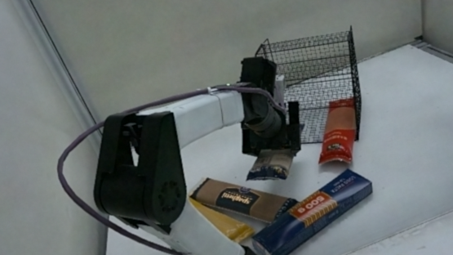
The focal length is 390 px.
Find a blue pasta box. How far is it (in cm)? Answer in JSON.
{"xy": [293, 221], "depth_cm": 79.0}
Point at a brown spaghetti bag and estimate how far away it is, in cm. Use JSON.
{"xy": [221, 191], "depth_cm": 94.7}
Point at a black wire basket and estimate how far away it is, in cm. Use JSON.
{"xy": [359, 103], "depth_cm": 112.0}
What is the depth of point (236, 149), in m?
1.142
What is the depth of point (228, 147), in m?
1.165
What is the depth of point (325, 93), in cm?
126.7
